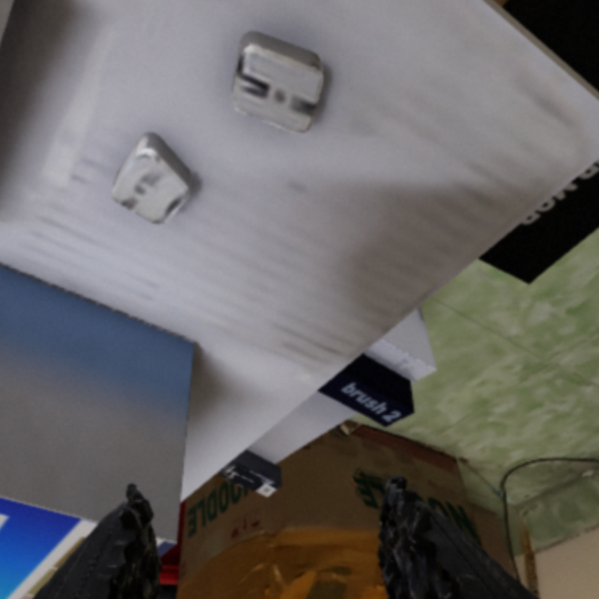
The physical width of the small grey block at [288, 93] comes out to 21 mm.
The camera is separated from the small grey block at [288, 93] by 142 mm.
